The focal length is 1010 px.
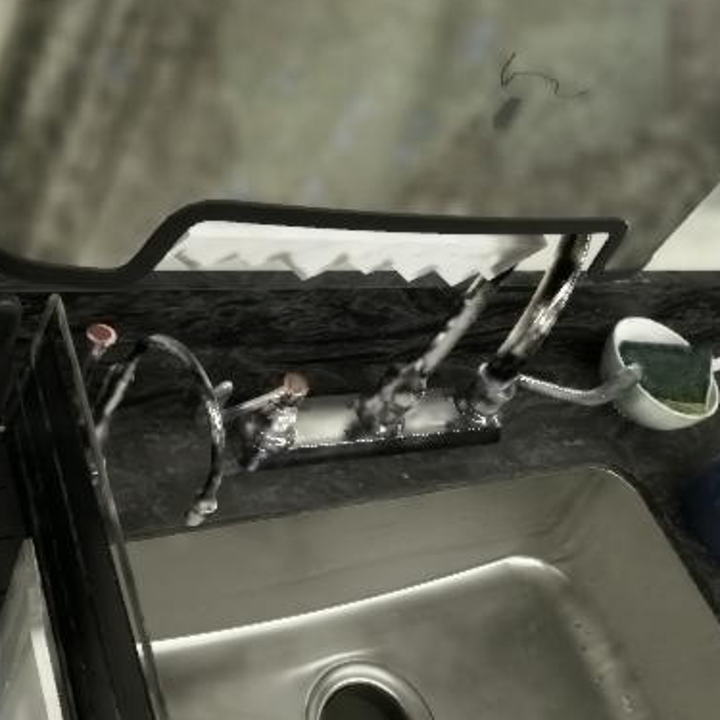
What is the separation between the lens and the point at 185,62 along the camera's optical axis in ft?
0.877

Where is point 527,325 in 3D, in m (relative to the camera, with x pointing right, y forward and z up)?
(0.088, 0.540, 0.020)

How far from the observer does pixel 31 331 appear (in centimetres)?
63.4

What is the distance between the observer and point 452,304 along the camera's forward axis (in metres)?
0.820

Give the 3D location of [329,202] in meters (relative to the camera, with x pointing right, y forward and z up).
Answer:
(-0.010, 0.336, 0.053)

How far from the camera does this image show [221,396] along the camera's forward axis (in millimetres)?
618

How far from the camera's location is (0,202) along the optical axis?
0.980 feet

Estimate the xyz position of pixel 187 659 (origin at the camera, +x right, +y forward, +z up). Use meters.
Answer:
(-0.129, 0.779, -0.220)

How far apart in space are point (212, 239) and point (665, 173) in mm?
187

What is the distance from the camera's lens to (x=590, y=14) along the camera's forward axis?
12.13 inches

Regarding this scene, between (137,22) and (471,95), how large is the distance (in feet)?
0.374

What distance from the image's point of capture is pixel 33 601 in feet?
1.179

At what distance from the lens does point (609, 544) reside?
0.957m

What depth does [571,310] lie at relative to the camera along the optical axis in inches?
36.05
